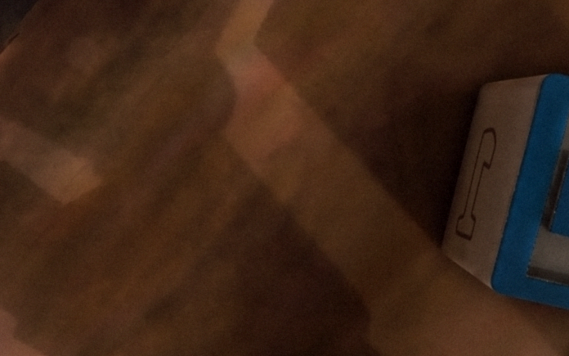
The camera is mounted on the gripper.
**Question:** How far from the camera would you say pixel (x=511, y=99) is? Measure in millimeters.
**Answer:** 114 millimetres

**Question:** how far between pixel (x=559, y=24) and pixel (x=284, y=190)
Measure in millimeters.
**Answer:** 52 millimetres

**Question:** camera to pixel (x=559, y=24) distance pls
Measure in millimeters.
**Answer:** 132 millimetres

